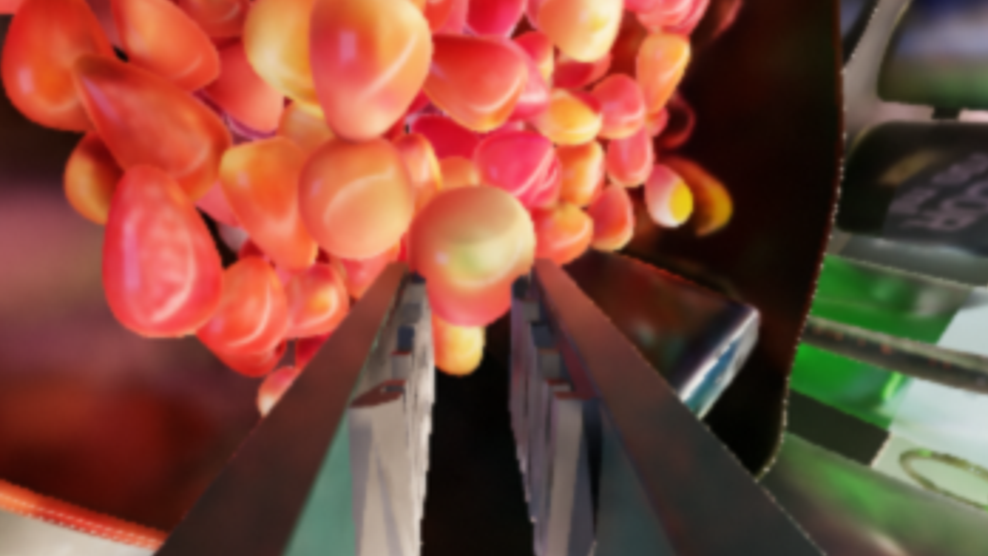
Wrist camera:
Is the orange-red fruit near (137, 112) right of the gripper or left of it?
Left.
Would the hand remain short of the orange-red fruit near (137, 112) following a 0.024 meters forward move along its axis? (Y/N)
N
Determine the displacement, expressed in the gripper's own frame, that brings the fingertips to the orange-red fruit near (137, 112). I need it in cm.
Move the gripper 6.1 centimeters left, 3.6 centimeters up and 1.2 centimeters forward.
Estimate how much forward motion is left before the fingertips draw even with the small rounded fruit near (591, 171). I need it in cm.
Approx. 9.4 centimeters.
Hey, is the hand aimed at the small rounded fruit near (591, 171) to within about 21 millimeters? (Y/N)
N
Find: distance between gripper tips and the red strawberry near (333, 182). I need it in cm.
I'd put it at 3.9 centimeters.
